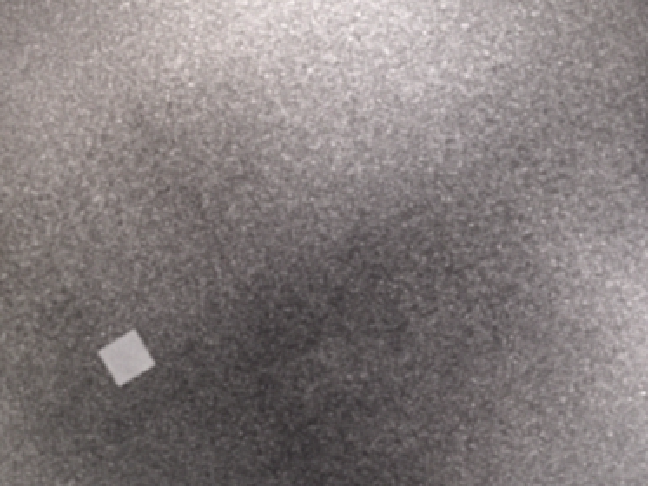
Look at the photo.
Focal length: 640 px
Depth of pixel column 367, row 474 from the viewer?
Around 283 mm.
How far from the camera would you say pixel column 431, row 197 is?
Around 281 mm.
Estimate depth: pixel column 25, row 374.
Around 289 mm.
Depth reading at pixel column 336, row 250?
Around 282 mm.
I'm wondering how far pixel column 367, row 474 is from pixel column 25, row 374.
Around 174 mm.
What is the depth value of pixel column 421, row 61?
Around 280 mm.
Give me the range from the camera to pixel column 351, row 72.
Around 282 mm.
